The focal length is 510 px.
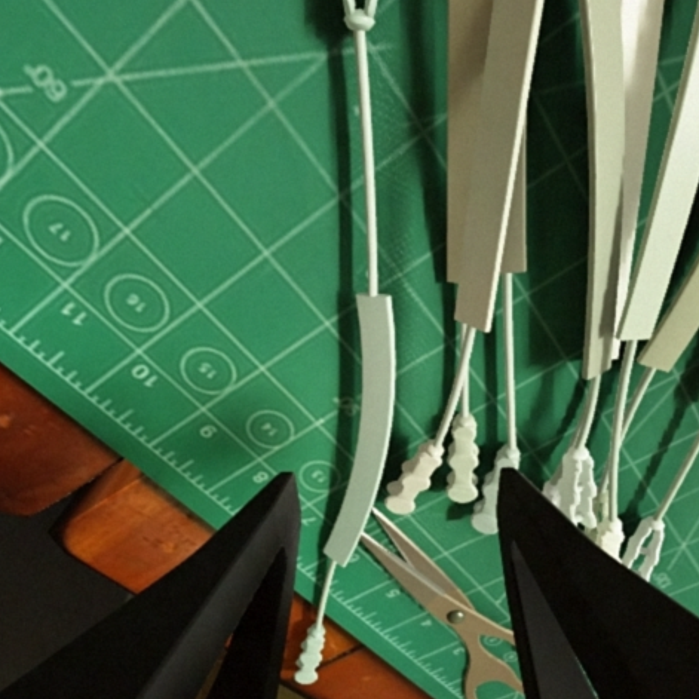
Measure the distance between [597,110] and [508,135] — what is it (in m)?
0.02

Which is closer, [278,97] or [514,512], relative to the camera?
[514,512]

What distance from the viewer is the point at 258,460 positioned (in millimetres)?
174

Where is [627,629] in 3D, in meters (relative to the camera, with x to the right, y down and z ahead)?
(0.031, 0.031, 0.052)

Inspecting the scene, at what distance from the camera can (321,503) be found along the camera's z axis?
182 mm

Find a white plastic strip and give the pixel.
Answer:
[342, 537]

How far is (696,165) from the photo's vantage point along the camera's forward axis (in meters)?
0.11

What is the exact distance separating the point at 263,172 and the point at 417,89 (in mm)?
42

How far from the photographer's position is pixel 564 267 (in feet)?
0.44

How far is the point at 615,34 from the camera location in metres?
0.10

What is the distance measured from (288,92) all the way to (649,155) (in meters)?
0.09

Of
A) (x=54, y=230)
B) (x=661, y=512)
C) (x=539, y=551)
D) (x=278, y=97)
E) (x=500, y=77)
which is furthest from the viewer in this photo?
(x=661, y=512)

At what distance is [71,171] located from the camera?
13.4 centimetres

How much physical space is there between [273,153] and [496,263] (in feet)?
0.20

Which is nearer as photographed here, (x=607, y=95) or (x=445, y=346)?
(x=607, y=95)

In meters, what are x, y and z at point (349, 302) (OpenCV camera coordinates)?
(0.001, -0.013, 0.144)

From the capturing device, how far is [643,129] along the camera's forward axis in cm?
11.2

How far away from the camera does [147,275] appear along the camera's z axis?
0.477 ft
